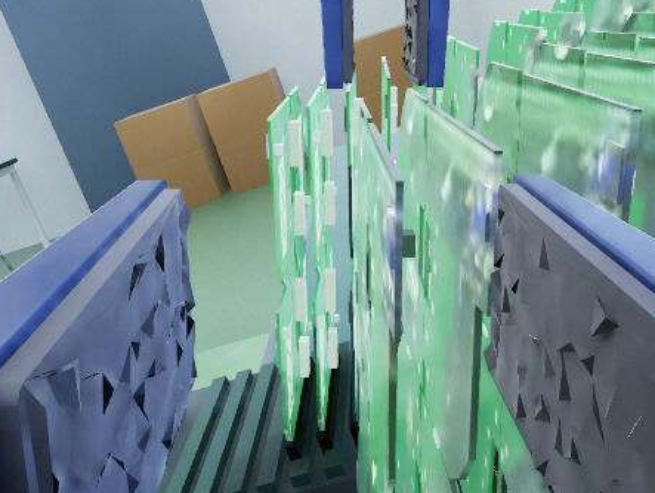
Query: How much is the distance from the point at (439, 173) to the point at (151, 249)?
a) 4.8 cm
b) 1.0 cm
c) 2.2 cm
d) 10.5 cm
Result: d) 10.5 cm
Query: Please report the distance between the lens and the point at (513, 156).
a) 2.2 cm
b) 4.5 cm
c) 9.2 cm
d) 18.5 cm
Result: d) 18.5 cm
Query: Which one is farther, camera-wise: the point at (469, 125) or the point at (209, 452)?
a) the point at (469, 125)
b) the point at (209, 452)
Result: b) the point at (209, 452)
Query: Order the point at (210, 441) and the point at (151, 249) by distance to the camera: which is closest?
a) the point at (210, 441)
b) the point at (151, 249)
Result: b) the point at (151, 249)
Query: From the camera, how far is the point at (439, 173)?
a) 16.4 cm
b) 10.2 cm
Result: a) 16.4 cm
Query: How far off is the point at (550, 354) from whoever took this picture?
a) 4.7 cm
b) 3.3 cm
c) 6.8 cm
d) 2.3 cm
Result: c) 6.8 cm
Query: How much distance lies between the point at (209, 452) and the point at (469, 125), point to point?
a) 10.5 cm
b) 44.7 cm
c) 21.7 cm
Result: c) 21.7 cm
